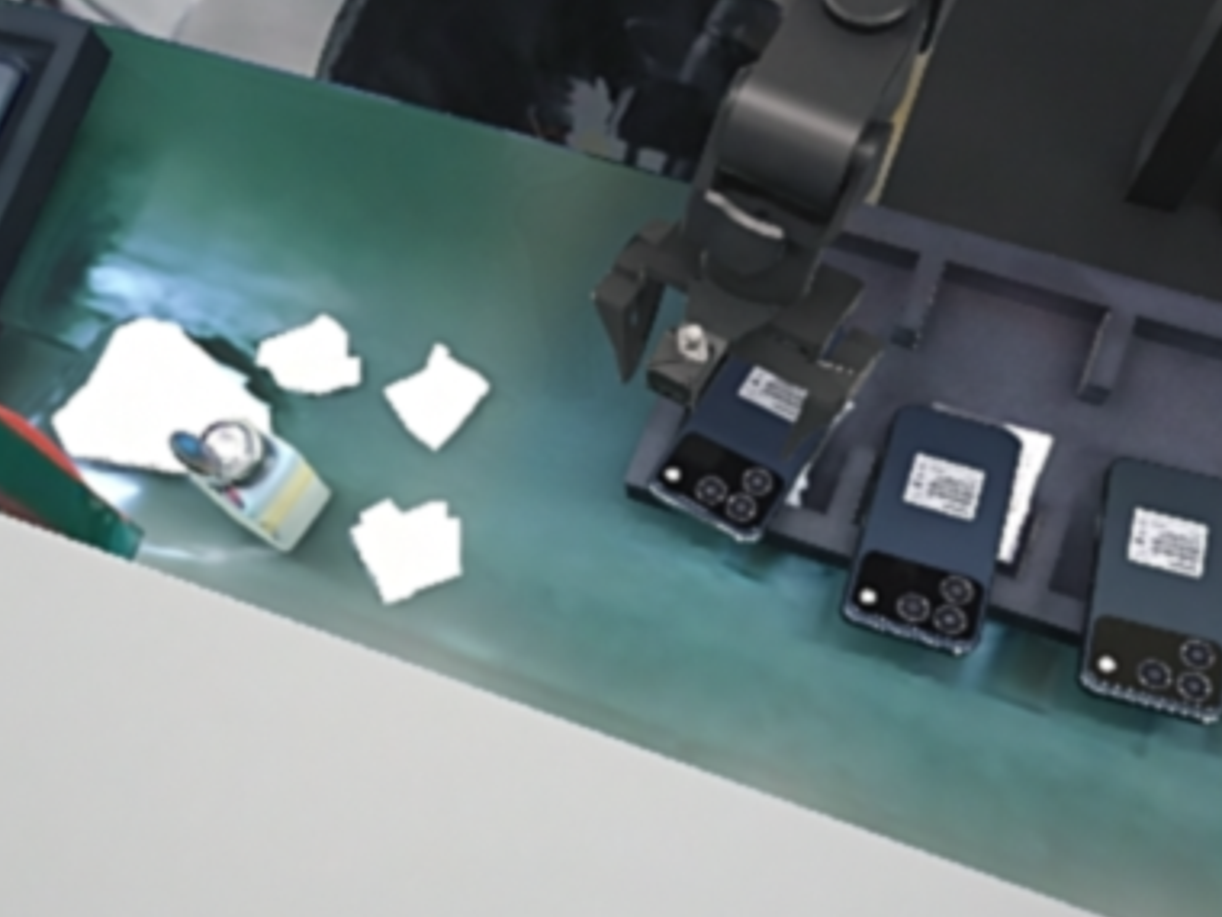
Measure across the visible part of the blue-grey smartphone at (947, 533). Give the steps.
True span ≈ 7.8 cm
Edge pixels: (865, 511), (1000, 548)
Span in pixels = √((1000 - 865)² + (548 - 511)²) = 140 px
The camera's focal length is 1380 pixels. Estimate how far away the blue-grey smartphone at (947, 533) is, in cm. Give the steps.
Distance from the camera = focal length × true span / span in pixels = 1380 × 7.8 / 140 = 76.9 cm
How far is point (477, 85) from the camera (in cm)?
131.8
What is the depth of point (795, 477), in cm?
81.5
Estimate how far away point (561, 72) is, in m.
1.311
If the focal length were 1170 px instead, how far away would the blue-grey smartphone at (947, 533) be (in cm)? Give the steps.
Distance from the camera = focal length × true span / span in pixels = 1170 × 7.8 / 140 = 65.2 cm
